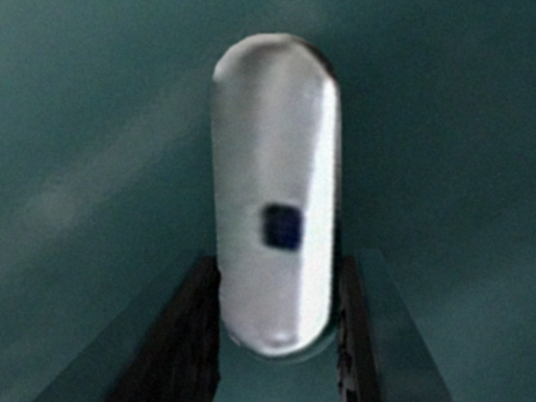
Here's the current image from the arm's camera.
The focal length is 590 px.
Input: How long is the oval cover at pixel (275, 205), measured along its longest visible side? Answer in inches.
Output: I make the oval cover at pixel (275, 205) about 2.1 in.
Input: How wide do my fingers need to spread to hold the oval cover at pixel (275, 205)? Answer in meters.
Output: Around 0.020 m, I'd say.
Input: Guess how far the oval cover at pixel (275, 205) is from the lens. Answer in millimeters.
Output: That's 90 mm.
